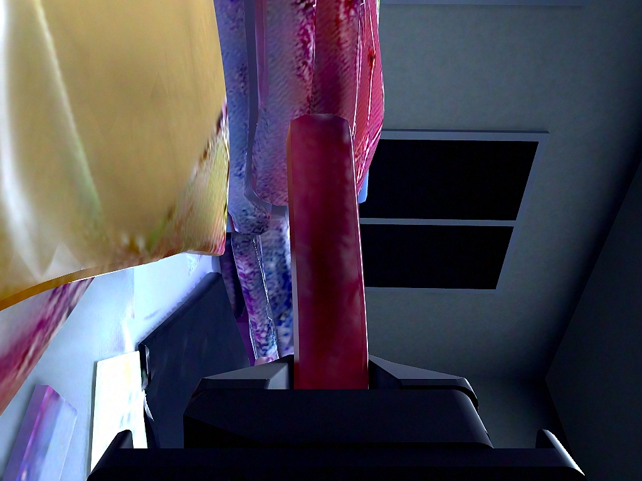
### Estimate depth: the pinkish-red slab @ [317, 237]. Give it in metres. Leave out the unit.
0.188

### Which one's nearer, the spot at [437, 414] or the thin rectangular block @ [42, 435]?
spot at [437, 414]

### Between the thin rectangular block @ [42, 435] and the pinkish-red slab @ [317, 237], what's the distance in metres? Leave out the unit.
0.193

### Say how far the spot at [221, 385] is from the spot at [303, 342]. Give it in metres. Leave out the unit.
0.049

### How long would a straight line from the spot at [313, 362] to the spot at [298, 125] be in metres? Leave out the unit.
0.088

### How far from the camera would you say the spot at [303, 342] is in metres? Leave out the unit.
0.178

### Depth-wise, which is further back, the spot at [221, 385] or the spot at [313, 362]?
spot at [313, 362]

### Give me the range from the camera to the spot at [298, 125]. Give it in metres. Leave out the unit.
0.199

